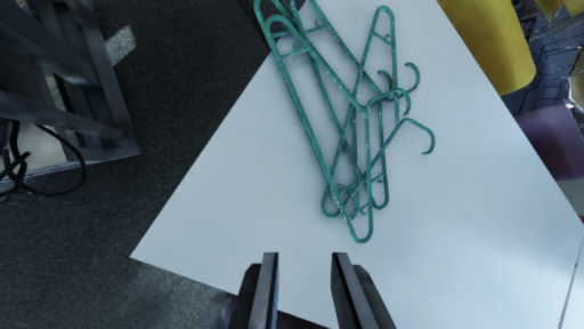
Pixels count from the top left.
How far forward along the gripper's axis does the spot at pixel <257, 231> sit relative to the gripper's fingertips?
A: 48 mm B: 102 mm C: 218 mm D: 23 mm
C: 218 mm
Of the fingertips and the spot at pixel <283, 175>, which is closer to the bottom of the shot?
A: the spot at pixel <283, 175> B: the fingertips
B: the fingertips
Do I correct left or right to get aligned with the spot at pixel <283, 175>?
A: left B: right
A: left
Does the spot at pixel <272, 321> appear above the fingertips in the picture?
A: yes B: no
B: no
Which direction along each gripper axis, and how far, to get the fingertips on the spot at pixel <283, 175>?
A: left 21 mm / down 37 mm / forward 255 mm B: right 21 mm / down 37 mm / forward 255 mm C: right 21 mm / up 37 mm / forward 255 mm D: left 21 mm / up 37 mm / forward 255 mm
A: left 21 mm / down 37 mm / forward 255 mm
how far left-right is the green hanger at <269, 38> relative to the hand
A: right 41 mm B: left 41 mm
B: left 41 mm
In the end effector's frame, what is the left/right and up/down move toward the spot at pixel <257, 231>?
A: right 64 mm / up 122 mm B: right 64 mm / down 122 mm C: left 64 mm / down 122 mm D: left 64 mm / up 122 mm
C: left 64 mm / down 122 mm
